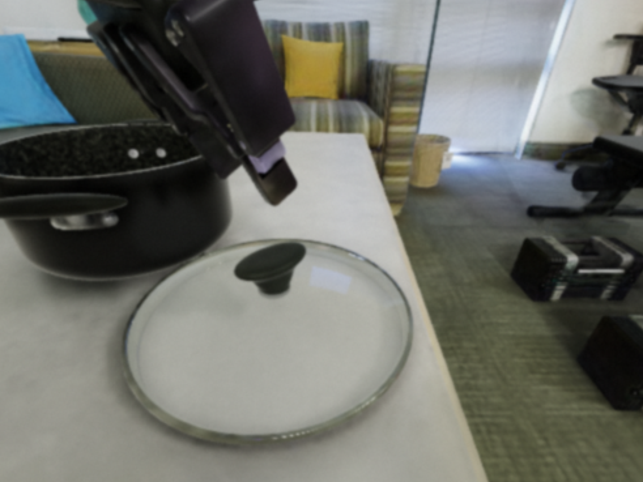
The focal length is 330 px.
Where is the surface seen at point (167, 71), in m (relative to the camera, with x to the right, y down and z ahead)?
(-0.067, -0.074, 0.149)

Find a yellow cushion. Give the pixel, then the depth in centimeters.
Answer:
(305,65), 152.0 centimeters

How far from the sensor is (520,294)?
102.6 centimetres

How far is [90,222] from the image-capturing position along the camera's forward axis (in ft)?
0.913

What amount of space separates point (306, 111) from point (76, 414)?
130.4 cm

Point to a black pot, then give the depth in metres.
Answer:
(52,203), 0.225 metres

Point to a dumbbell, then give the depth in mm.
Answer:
[540,267], 964 mm

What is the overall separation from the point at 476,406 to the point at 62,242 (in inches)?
30.52

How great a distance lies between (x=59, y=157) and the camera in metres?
0.413

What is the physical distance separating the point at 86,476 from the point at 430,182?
190.3 centimetres

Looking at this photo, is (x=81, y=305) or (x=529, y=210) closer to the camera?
(x=81, y=305)

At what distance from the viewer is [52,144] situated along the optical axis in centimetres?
40.4

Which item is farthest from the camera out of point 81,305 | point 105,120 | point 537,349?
point 105,120

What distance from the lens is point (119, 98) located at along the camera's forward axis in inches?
43.57

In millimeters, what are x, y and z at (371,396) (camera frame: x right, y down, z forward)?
(33, 100, 202)

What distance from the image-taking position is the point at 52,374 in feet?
0.768

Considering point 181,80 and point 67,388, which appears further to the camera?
point 67,388

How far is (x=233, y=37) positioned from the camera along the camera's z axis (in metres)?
0.119

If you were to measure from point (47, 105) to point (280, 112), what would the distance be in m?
1.251

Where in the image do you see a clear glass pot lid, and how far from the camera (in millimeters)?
(220,344), 221 millimeters

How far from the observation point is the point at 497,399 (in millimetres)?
698
